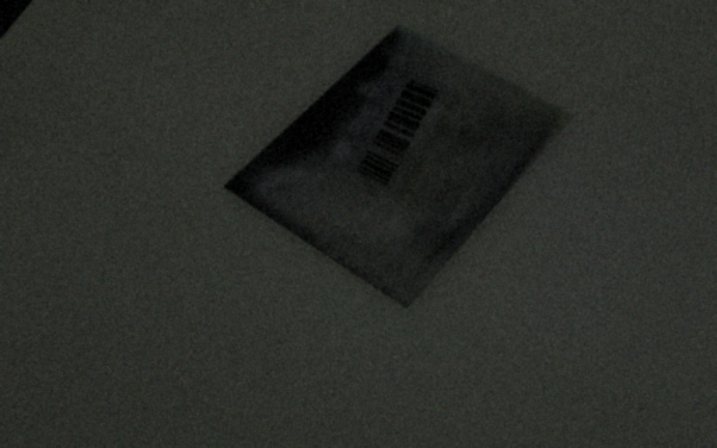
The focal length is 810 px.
Seen from the camera, the small packet at (354,168) lies at a depth of 33.4 centimeters.
Seen from the camera, pixel (357,90) lies further off than pixel (581,289) by about 5.6 centimeters.
Pixel (265,388) is at a depth of 28.9 centimeters.
Relative to the camera, pixel (53,200) sits at a depth of 33.9 centimeters.
Pixel (423,9) lies at roughly 39.5 centimeters from the camera.
